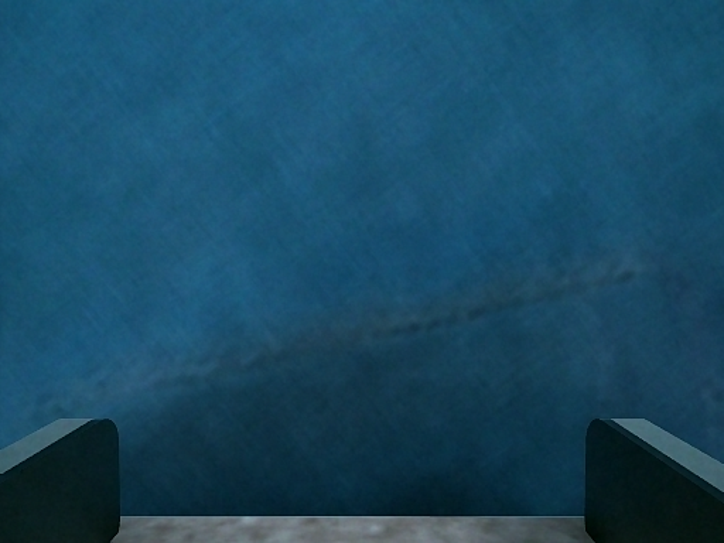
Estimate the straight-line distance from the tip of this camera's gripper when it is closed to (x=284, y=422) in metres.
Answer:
0.039

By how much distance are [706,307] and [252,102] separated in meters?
0.113

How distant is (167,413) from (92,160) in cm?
6.0

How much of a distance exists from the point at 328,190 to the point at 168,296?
44mm

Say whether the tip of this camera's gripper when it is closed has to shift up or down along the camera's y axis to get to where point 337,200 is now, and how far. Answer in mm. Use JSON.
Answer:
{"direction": "up", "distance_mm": 49}

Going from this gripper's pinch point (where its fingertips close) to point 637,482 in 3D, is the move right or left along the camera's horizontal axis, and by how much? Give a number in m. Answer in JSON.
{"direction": "right", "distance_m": 0.037}

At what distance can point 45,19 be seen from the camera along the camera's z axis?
0.333 ft

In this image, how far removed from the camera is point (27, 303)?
10.8cm

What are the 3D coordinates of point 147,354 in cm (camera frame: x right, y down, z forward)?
(-5.0, 1.9, 11.0)

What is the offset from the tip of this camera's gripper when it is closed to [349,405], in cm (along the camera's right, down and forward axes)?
(-0.1, -0.1, 3.5)

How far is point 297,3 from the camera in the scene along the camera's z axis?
101 mm

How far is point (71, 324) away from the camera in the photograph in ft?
0.357

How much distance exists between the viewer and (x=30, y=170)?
10.5cm

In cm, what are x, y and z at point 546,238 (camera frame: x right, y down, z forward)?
(4.2, -0.8, 10.7)

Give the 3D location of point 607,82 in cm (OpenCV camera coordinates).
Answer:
(5.4, -4.1, 10.3)

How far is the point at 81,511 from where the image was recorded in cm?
6.4

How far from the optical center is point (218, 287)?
108mm

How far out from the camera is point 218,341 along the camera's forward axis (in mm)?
109

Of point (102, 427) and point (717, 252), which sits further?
point (717, 252)

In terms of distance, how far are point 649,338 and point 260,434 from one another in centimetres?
9.3

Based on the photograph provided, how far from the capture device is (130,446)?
11.2cm

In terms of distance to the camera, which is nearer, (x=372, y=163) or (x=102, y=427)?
(x=102, y=427)

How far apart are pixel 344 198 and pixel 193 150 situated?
3.5 centimetres

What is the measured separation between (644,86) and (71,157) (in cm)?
12.7

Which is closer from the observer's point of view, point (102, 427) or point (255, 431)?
point (102, 427)
